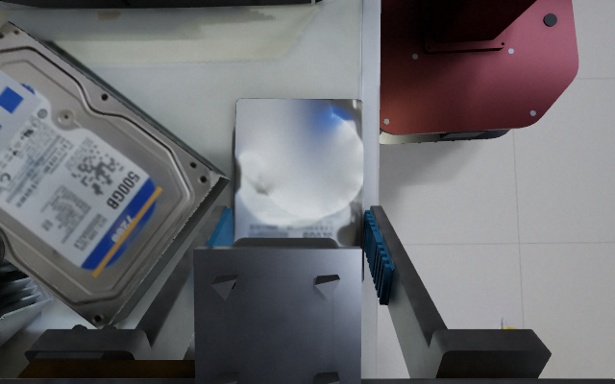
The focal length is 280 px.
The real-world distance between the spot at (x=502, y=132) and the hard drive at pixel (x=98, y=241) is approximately 821 mm.
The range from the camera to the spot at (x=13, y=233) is 153 mm.
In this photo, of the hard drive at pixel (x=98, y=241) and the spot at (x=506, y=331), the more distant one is the hard drive at pixel (x=98, y=241).
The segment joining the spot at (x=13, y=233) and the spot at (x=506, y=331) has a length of 225 mm.
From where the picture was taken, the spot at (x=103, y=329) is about 74 mm away.
